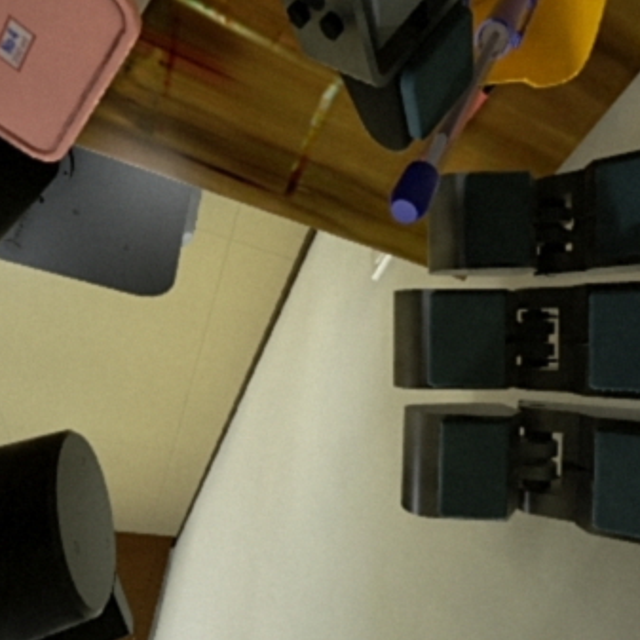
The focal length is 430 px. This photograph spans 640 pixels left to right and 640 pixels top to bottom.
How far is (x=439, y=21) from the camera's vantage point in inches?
3.33

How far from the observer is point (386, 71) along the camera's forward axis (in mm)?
82

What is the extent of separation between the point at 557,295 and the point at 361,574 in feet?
1.430

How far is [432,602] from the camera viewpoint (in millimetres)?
314

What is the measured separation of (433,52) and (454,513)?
97 mm

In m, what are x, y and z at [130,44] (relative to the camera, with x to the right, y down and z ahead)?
(-0.086, -0.129, 0.219)

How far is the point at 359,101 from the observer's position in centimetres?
10.0

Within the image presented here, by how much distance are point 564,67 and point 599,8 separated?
24 millimetres

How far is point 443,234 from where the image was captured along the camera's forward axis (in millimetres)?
106

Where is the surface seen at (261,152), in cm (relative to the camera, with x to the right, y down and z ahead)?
(-3.9, -12.4, 33.1)

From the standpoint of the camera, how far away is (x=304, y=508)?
0.687 metres

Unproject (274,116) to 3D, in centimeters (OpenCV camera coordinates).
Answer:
(-2.7, -14.1, 31.1)

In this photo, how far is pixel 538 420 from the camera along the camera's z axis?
98 mm

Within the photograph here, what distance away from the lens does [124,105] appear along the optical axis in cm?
31.4

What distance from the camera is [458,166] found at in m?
0.325
